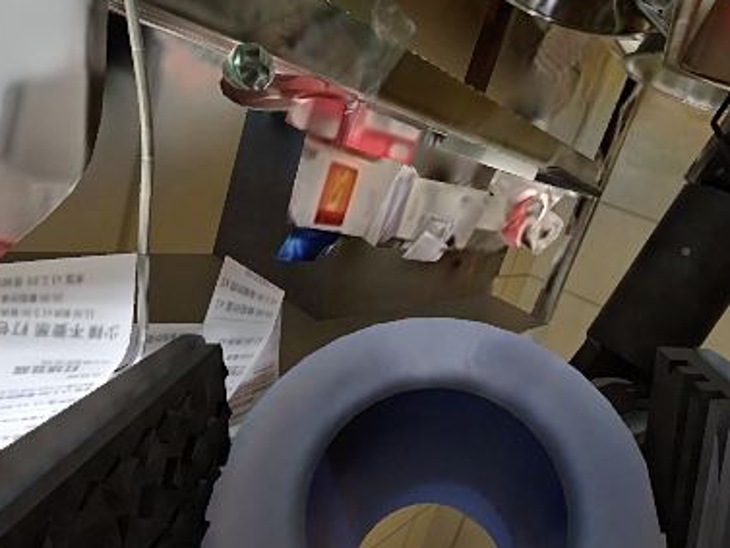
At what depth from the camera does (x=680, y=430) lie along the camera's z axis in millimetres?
56

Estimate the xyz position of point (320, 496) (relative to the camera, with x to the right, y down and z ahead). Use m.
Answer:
(-0.005, 0.030, 0.074)

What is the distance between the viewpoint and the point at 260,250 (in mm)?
692

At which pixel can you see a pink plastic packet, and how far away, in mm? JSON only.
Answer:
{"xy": [310, 119], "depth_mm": 409}

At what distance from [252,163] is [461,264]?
0.347 metres

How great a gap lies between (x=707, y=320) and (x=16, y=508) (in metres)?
0.262

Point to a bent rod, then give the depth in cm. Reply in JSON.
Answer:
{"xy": [144, 277], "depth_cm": 23.1}

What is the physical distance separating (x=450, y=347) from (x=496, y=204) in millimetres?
661

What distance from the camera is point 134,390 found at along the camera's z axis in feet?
0.184

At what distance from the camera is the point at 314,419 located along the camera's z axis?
0.238 feet

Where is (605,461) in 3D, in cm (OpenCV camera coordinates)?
(3.0, 2.4, 6.5)

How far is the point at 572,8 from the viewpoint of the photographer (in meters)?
0.791

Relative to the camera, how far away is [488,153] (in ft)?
1.896

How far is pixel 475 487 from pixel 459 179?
2.239 feet

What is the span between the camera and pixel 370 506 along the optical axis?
0.337 feet

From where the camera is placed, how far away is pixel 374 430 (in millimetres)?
80
